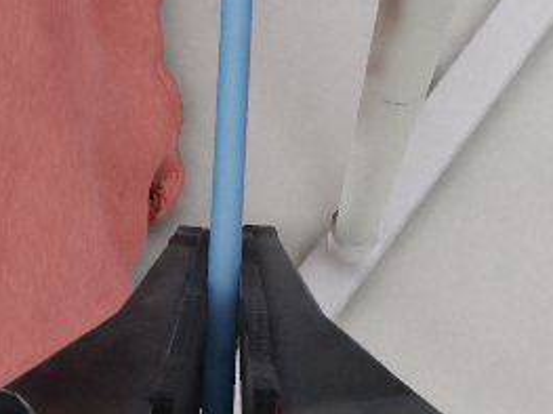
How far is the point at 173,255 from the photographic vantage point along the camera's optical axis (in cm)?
13.5

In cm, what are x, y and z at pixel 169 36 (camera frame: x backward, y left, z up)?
(-57.1, 5.6, 8.8)

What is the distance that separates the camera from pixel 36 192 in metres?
0.31

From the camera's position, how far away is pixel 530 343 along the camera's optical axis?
53.6 cm

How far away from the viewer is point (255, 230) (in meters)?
0.15

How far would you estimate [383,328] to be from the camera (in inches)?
21.07

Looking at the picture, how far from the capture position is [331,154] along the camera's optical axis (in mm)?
558

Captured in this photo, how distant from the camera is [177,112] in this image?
1.800 ft

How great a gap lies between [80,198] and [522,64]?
0.29 m

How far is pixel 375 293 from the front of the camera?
54.0cm

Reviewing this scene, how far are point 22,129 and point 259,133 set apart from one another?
27.3cm

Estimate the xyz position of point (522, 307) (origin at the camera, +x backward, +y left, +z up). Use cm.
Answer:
(-54.0, -12.2, -5.0)

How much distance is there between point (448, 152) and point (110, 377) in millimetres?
458

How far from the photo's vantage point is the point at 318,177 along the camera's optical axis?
554 millimetres

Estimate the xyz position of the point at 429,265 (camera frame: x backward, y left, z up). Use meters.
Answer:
(-0.544, -0.076, -0.029)

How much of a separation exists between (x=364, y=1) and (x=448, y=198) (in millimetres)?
115
